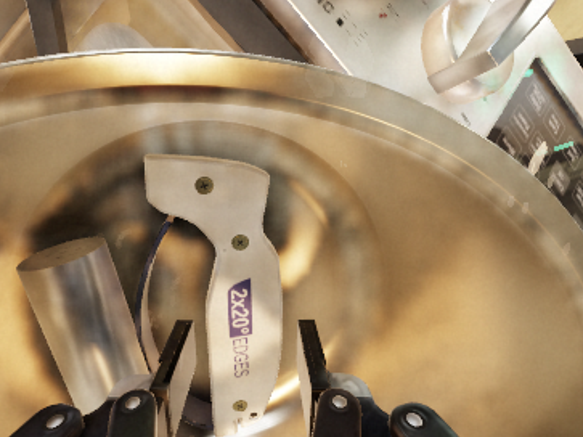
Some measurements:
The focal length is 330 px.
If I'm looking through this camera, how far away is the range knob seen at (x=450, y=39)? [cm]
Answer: 16.2 cm
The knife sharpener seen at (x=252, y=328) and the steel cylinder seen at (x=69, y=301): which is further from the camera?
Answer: the knife sharpener
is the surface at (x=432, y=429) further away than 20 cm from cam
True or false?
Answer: false
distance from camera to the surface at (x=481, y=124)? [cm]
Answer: 19.4 cm
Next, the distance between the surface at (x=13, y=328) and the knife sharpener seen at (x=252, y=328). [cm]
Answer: 9.7 cm
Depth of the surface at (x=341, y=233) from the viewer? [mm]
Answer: 161 mm
